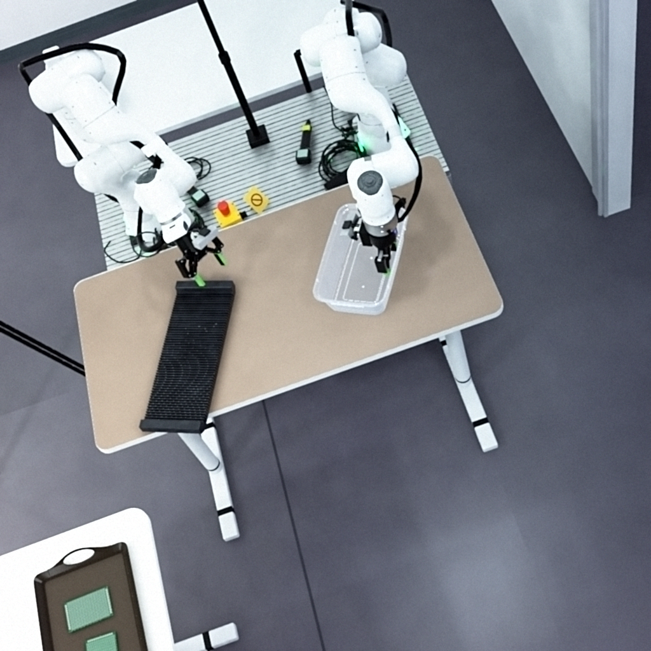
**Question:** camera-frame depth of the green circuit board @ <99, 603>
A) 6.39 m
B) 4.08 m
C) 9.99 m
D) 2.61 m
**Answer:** D

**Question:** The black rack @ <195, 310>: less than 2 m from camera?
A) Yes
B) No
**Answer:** B

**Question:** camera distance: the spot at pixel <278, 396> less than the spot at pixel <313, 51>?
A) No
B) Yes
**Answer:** A

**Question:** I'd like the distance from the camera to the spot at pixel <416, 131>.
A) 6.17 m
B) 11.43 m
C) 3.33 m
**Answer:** C

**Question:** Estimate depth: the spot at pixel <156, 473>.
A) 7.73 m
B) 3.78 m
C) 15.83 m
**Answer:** B

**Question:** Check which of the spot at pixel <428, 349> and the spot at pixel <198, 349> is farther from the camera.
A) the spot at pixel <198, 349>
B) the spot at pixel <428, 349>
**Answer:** B

